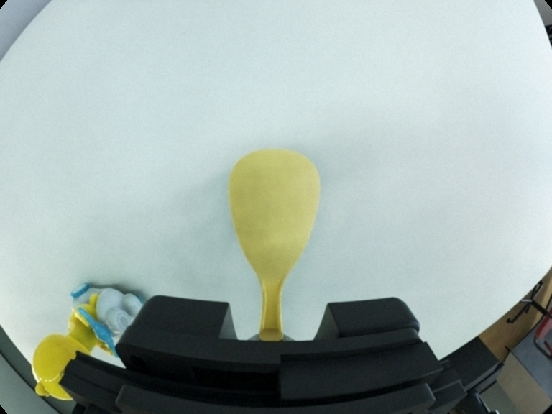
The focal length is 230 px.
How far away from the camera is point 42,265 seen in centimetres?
16.7

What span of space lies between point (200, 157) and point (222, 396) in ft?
0.458

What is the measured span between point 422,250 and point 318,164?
0.122 meters

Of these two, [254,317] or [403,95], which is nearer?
[403,95]

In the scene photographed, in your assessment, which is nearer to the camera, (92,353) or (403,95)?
(403,95)

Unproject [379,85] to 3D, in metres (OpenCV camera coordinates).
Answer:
(0.072, -0.085, 0.137)

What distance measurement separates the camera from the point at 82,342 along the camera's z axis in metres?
0.117

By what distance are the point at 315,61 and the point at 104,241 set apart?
214 mm

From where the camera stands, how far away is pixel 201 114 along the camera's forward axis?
0.456ft

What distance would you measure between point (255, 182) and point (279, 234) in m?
0.025

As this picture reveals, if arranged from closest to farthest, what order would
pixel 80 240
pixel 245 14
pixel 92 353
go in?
pixel 245 14 → pixel 80 240 → pixel 92 353

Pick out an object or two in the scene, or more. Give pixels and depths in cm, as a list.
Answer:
- yellow utensil [272, 228]: 10.1 cm

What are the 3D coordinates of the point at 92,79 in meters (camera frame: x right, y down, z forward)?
(-0.144, -0.100, 0.124)

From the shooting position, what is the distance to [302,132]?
0.476 feet

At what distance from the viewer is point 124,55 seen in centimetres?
12.2

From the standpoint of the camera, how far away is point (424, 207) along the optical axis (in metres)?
0.163

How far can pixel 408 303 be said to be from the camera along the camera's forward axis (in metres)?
0.191

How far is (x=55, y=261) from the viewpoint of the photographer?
0.166 metres
